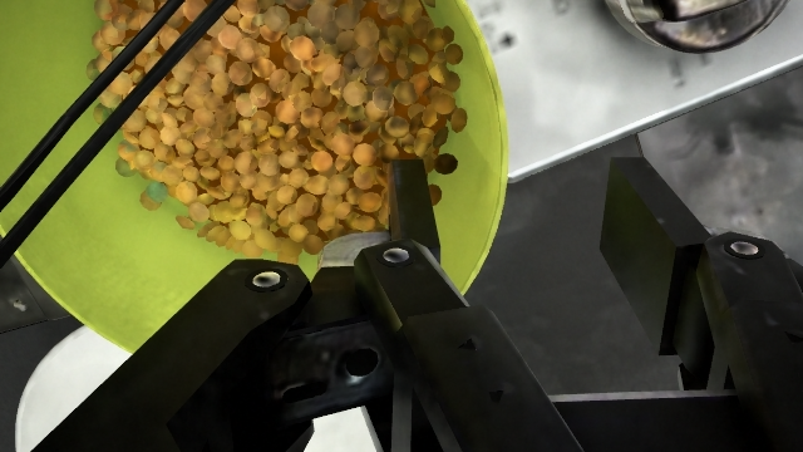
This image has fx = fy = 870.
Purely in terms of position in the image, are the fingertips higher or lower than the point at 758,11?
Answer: Lower
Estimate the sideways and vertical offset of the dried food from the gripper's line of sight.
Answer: 5.2 centimeters to the left, then 0.8 centimeters up
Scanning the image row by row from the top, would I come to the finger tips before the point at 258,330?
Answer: Yes
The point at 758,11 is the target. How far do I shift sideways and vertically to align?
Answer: 7.2 centimeters to the right, then 2.3 centimeters up
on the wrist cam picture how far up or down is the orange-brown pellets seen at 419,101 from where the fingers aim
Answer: 0.5 centimeters up
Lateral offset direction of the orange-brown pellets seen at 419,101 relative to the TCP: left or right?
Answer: Left
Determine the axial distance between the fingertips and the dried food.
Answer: 5.2 centimeters
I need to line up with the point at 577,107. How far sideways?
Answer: 3.2 centimeters to the right
